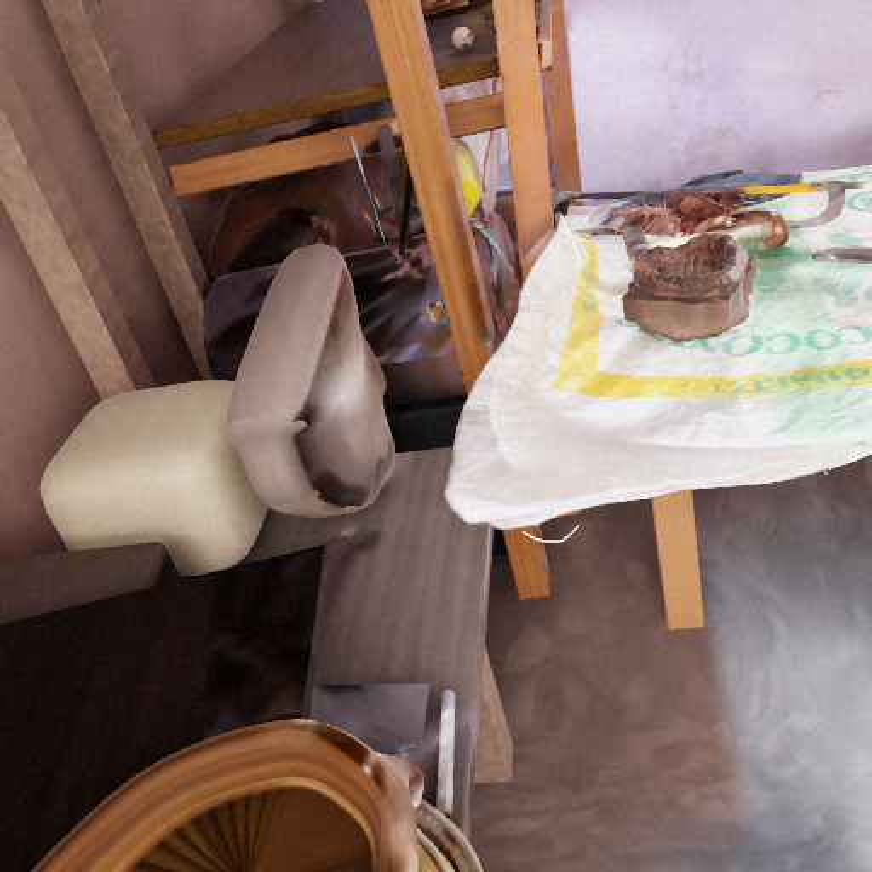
Work out how far the hacksaw at (x=838, y=188) is from the dark brown motor stator at (x=683, y=307).

389 mm

Let's figure out how wide the dark brown motor stator at (x=683, y=307) is.

147 mm

closest to cam between the hacksaw at (x=838, y=188) and the dark brown motor stator at (x=683, y=307)?

the dark brown motor stator

